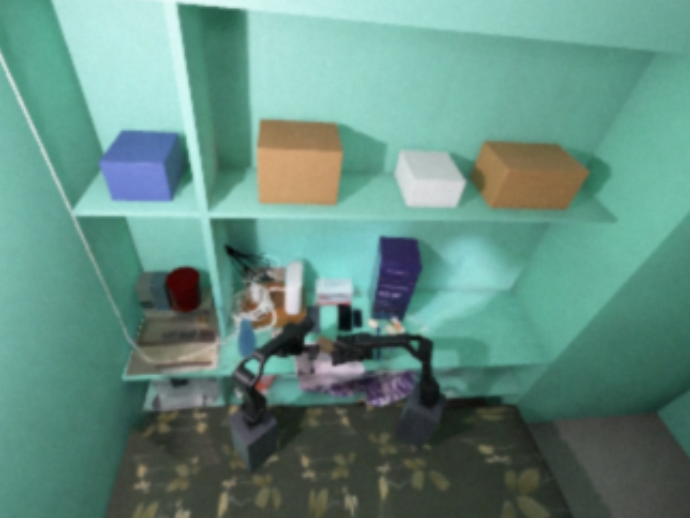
The distance separating the dark purple speaker box at 403,260 and the spot at pixel 650,99 is roughly 3.7 feet.
The distance between the lens and the dark purple speaker box at 403,260 is 5.6 feet.
The vector from the spot at pixel 213,202 to the cardboard carton at 316,146 has a length of 1.4 feet.
